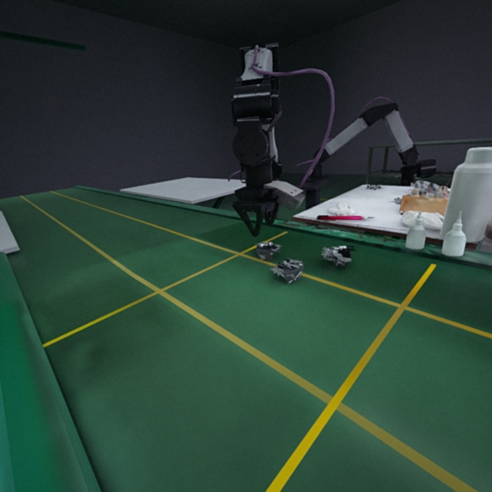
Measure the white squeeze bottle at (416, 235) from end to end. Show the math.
Physical size ≈ 6.6 cm
Edges: (414, 249), (419, 218)
Size in the image = √((419 − 414)² + (249 − 218)²) = 31 px
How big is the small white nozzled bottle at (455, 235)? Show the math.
Physical size ≈ 6.3 cm
Edges: (451, 256), (458, 224)
Size in the image = √((458 − 451)² + (256 − 224)²) = 33 px
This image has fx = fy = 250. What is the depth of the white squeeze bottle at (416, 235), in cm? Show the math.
Distance = focal length × physical size ÷ size in the image = 250 × 6.6 ÷ 31 = 53.2 cm
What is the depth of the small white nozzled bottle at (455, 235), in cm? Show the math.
Distance = focal length × physical size ÷ size in the image = 250 × 6.3 ÷ 33 = 47.7 cm
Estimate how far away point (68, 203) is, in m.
1.554
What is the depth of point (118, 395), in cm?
28.0
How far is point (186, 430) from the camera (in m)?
0.239
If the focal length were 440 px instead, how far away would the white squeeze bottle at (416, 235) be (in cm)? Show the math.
Distance = focal length × physical size ÷ size in the image = 440 × 6.6 ÷ 31 = 93.7 cm
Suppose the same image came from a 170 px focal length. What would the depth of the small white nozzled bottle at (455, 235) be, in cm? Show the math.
Distance = focal length × physical size ÷ size in the image = 170 × 6.3 ÷ 33 = 32.5 cm
